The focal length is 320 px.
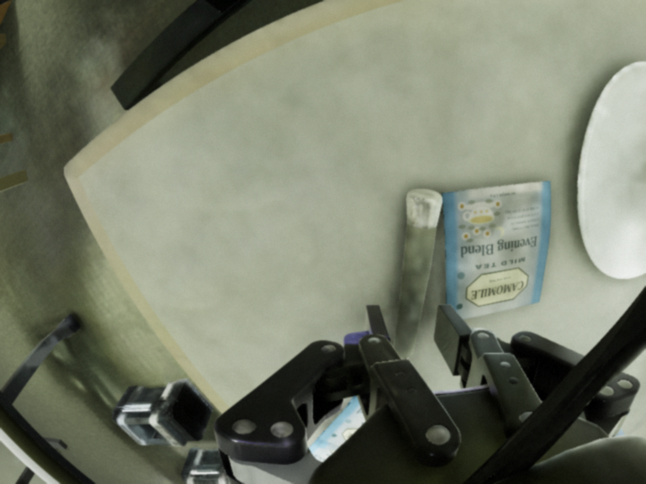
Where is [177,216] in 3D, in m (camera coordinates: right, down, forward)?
(-0.079, -0.014, 0.160)

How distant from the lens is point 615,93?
10.6 centimetres

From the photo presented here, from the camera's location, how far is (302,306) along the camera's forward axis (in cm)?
17.7

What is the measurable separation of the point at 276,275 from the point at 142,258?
0.278 feet

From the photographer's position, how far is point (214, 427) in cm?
6.9

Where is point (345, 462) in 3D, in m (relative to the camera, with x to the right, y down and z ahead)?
(0.005, 0.051, 0.061)

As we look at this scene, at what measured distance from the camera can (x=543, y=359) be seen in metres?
0.096

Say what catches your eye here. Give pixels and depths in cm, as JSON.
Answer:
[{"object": "flat packet", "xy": [479, 249], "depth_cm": 15.3}, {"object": "spoon", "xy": [422, 223], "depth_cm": 14.1}]

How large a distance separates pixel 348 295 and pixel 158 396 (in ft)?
3.214

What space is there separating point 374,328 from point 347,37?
0.130 meters

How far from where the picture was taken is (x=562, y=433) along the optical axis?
0.028 meters

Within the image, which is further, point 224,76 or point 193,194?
point 193,194

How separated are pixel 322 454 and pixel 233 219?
0.215 metres

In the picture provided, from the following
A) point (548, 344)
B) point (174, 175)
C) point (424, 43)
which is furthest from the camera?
point (174, 175)

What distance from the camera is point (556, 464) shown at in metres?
0.028

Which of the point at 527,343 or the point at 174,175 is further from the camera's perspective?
the point at 174,175

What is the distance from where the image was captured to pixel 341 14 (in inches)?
4.66

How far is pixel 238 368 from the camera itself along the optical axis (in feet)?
0.658
